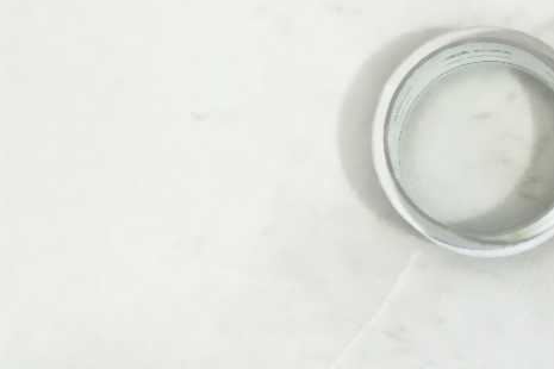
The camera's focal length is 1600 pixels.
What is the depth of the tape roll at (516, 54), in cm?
63.7
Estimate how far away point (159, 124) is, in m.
0.694
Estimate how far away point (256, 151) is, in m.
0.690
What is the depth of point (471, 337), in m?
0.676
